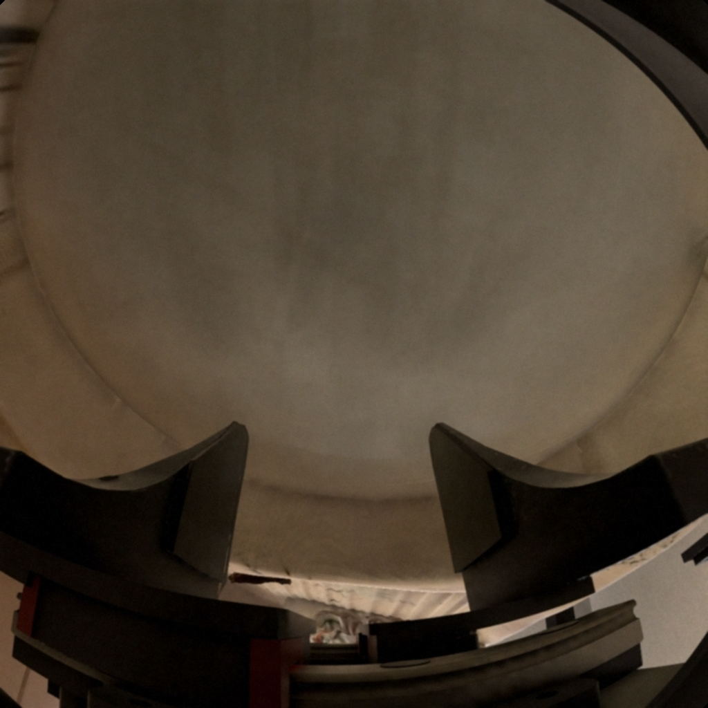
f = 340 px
**Tell me whether the surface at (86, 413) is closer to the camera than the surface at (553, 79).**
No

**What's the 3D distance the surface at (86, 413) to the surface at (119, 236)?**
13.7 cm

**Am I right that the surface at (119, 236) is closer to the camera than the surface at (43, 431), or not?**
Yes

**the surface at (5, 203) vs the surface at (0, 430), which is further away**
The surface at (0, 430)

**What distance separates the surface at (0, 430) from the surface at (406, 464)?**
29.9 cm

**Find the depth of the surface at (406, 464).**
21.5 cm

**Estimate the distance that separates the surface at (5, 203) and the surface at (43, 431).**
15.6 cm

